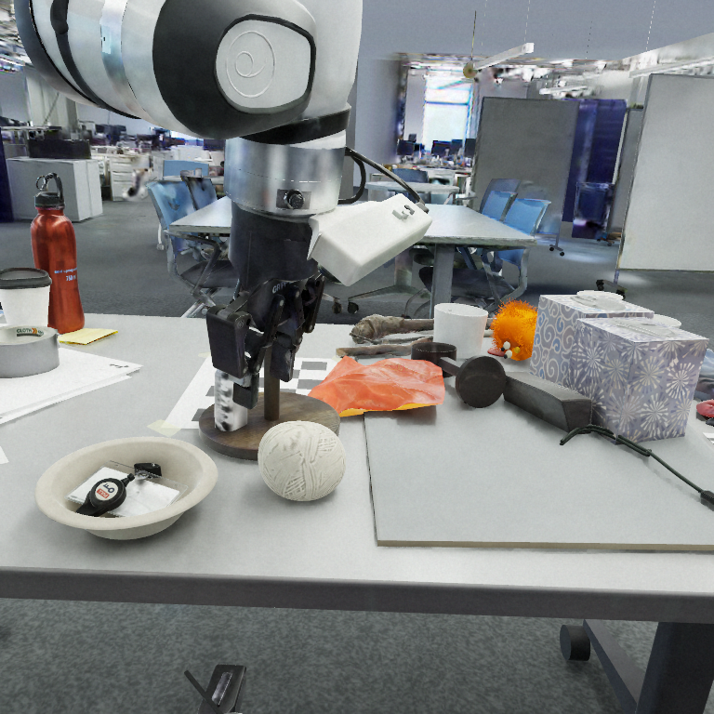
Between the grey tape roll at x=33, y=348 and point x=305, y=208, the one lying at greater depth is the grey tape roll at x=33, y=348.
Behind the grey patterned tissue boxes at x=638, y=367, at a greater camera distance, sits the white paper sheets at x=75, y=365, by 19.5 cm.
As far as I can tell, point x=589, y=533 is 56.3 cm from the camera.
